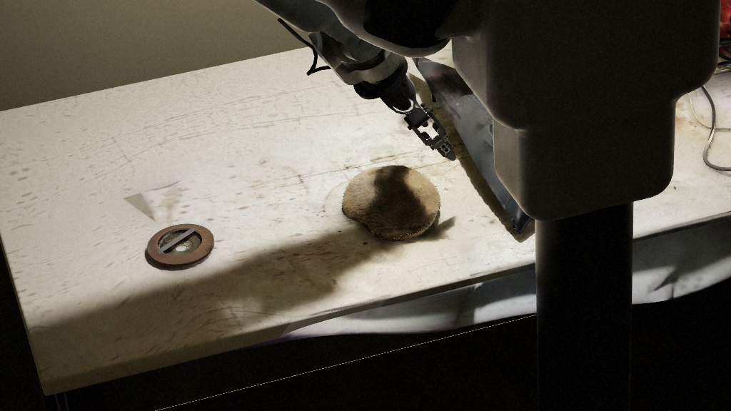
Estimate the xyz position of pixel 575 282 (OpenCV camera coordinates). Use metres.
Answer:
(0.277, 0.102, 2.422)

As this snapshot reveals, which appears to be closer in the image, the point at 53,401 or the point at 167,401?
the point at 53,401

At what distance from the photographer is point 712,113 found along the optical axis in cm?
292.4

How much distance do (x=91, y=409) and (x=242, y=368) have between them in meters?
1.145

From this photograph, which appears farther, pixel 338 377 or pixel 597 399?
pixel 338 377

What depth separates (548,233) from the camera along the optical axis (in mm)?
2405

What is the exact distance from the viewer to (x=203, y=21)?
325.3 centimetres

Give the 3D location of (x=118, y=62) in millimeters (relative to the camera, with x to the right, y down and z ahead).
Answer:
(-436, -252, 3242)

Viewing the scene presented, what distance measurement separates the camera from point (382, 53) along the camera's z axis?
251.9 centimetres

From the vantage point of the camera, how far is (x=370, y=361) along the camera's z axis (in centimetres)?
375.4

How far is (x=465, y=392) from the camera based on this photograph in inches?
143.79

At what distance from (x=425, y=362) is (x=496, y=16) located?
5.532 feet

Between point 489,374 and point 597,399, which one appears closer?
point 597,399

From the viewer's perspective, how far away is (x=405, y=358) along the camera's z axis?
12.317ft

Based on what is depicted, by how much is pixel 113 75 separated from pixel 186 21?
0.531ft

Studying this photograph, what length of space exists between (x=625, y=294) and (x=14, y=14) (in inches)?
48.93

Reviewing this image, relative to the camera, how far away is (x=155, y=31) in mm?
3234

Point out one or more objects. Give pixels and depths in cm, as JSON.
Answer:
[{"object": "dark cord", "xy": [725, 169], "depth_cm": 276.8}]
